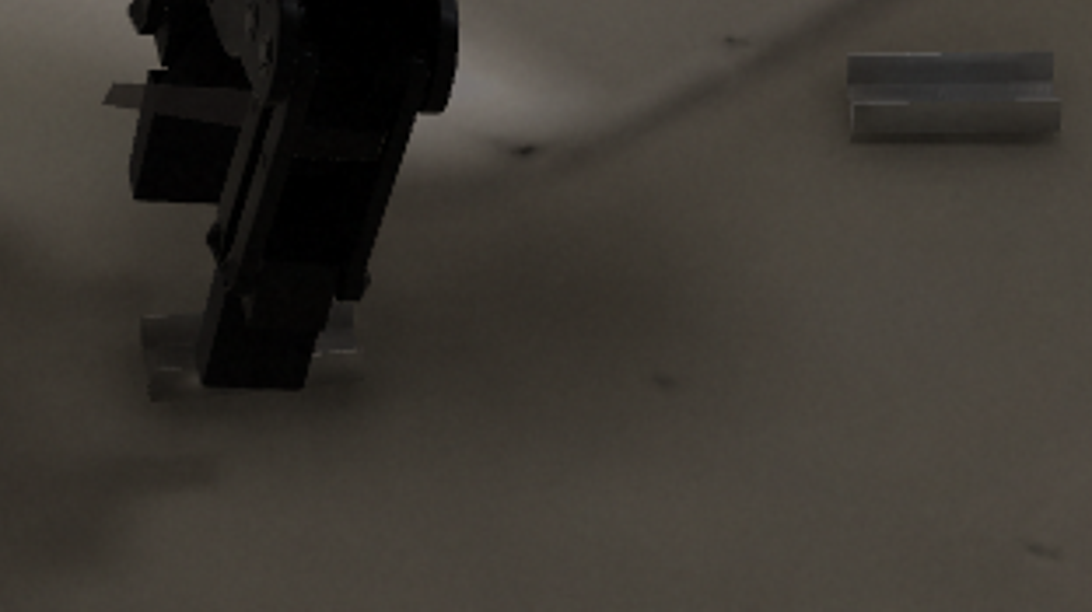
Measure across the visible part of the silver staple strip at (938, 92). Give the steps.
Physical size ≈ 3.2 cm
Edges: (847, 92), (1052, 92)
Size in the image = 1052 - 847 = 205 px
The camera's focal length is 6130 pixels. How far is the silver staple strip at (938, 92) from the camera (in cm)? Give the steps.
Distance from the camera = focal length * physical size / size in the image = 6130 * 3.2 / 205 = 95.7 cm
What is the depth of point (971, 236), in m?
0.926
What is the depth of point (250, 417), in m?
0.898
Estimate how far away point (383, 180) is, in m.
0.834
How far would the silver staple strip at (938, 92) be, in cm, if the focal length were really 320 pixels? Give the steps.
Distance from the camera = focal length * physical size / size in the image = 320 * 3.2 / 205 = 5.0 cm
